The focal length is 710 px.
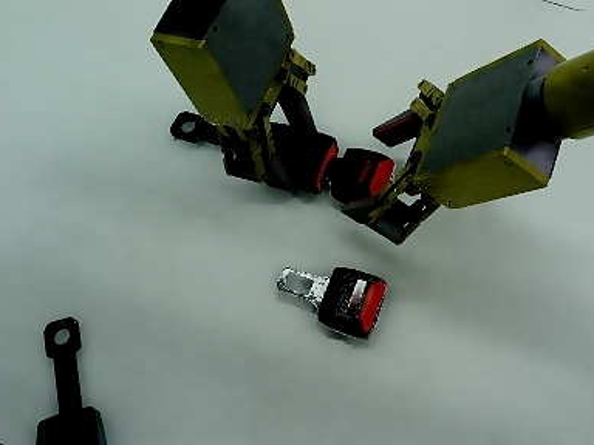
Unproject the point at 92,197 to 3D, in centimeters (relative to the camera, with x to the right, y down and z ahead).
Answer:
(-18.8, -2.3, 66.6)

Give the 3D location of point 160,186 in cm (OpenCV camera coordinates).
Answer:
(-12.6, -3.4, 66.5)

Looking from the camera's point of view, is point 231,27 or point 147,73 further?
point 147,73

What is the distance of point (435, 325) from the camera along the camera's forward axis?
1.947ft

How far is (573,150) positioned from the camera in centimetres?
64.8

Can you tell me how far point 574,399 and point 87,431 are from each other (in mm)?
382

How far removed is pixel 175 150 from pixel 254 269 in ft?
0.471

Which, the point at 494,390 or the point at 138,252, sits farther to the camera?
the point at 138,252

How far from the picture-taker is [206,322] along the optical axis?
610mm

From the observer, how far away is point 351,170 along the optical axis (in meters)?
0.625

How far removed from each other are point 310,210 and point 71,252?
8.47 inches

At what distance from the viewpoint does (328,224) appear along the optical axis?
637 mm

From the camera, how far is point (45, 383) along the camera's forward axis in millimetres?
600

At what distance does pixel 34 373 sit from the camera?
604mm

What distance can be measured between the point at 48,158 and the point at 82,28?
151 millimetres

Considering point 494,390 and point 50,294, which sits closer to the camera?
point 494,390

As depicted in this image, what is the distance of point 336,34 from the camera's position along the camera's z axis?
71.8 cm
